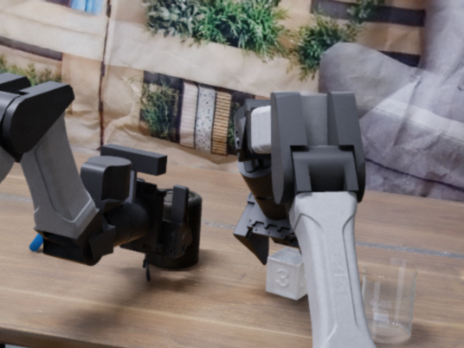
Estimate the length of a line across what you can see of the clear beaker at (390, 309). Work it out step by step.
Actual span ≈ 11.6 cm
Endpoints: (390, 257), (390, 342)
Span in pixels = 342 − 257 = 85 px
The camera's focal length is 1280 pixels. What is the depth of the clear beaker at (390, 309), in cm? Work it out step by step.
Depth = focal length × actual span ÷ span in pixels = 1280 × 11.6 ÷ 85 = 174.7 cm
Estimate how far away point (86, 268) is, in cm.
185.6
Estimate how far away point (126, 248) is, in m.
1.792
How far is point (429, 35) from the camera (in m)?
2.173
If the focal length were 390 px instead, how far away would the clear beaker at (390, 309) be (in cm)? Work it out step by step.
Depth = focal length × actual span ÷ span in pixels = 390 × 11.6 ÷ 85 = 53.2 cm
